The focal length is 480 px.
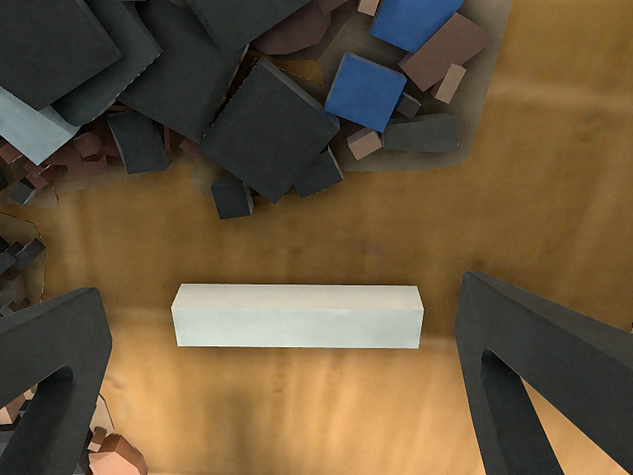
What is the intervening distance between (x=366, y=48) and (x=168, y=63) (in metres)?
0.031

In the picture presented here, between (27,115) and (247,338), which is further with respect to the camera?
(247,338)

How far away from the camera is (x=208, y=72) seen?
7.2 cm

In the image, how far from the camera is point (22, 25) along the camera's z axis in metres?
0.062

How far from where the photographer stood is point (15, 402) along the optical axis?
113mm

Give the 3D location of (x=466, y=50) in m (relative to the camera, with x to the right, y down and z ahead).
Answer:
(0.023, -0.028, 0.074)

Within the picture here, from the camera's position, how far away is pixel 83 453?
0.118m

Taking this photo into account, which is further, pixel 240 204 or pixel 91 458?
pixel 91 458

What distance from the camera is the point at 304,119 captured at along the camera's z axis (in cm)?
7.6

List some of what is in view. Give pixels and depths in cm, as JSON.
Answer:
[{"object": "long white brick", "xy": [325, 328], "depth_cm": 9.6}]

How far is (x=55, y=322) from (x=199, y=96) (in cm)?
4.1

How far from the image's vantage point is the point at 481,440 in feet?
0.259

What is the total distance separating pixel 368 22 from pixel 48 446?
0.082m

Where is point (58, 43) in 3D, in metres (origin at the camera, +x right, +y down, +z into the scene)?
(-0.034, -0.026, 0.064)

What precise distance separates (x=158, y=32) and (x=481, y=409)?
7.6 cm

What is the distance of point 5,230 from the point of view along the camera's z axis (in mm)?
94

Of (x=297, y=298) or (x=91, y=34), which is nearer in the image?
(x=91, y=34)

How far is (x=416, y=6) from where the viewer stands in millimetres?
70
